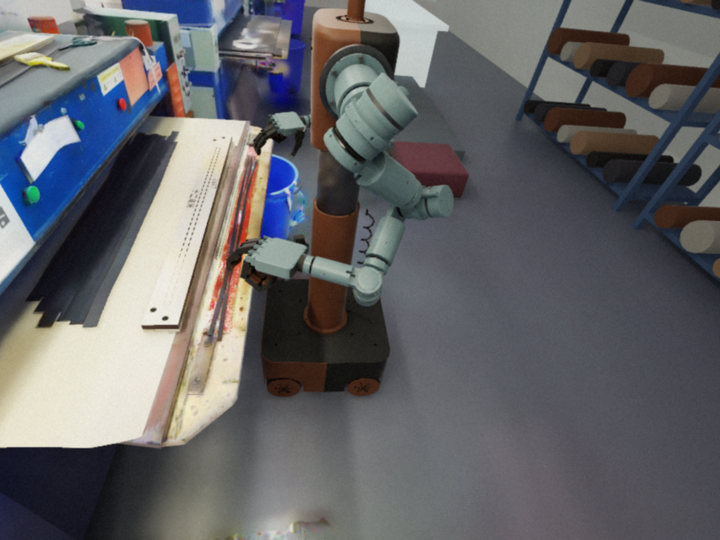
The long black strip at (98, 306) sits 83.1 centimetres from the camera.
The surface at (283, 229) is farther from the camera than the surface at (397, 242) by 138.1 centimetres.
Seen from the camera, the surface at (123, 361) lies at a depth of 74.5 centimetres.
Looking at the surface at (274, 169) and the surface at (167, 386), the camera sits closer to the surface at (167, 386).
